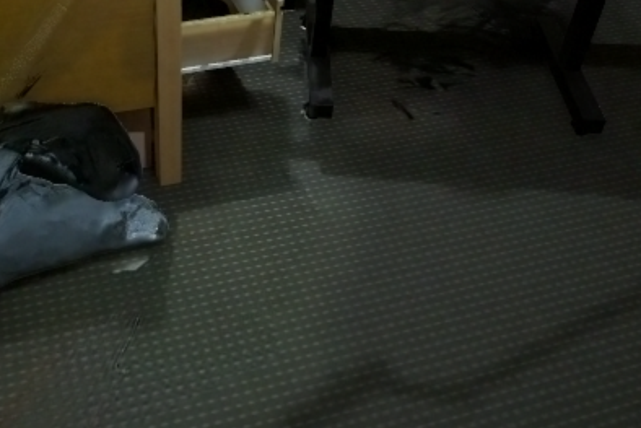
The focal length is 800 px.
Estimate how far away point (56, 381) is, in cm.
174.8
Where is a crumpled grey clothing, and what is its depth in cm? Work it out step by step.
Pixel: (7, 231)
Edges: (9, 149), (50, 269)
Size in the image = sqrt((50 - 9)^2 + (269 - 149)^2) = 127 px
Real size ≈ 30.6 cm
Depth = focal length * real size / size in the image = 800 * 30.6 / 127 = 192.8 cm
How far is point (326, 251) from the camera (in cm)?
207.6
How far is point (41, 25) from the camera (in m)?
1.85
